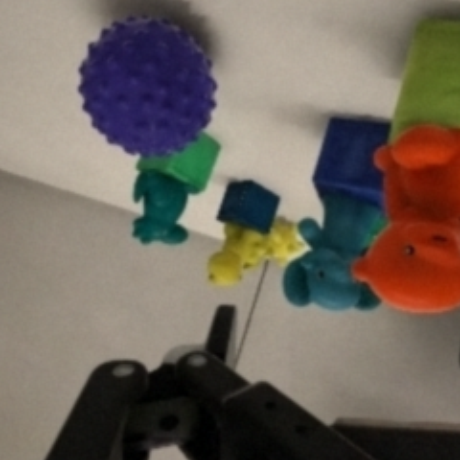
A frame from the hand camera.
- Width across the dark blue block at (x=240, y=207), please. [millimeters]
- The dark blue block at (x=240, y=207): about 71 mm.
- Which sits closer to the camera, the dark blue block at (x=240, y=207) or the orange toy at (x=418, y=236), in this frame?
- It looks like the orange toy is nearer.
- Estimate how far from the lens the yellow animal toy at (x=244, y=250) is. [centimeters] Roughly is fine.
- 51 cm, roughly.
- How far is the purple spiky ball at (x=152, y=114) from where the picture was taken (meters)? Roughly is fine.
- Roughly 0.23 m from the viewpoint.
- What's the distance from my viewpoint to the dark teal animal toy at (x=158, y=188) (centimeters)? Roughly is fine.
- Its depth is about 38 cm.
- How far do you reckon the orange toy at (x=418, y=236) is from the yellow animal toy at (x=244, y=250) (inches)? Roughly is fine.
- Roughly 14 in in a straight line.
